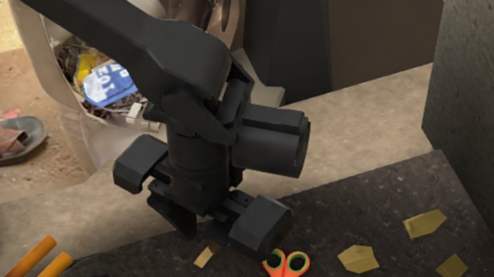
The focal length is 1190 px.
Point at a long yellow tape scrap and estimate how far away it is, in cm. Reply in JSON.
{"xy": [410, 225], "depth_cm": 127.8}
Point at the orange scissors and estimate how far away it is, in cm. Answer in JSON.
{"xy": [291, 273], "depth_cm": 124.3}
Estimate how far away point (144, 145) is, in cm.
120.7
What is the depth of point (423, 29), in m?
1.690
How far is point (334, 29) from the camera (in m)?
1.699
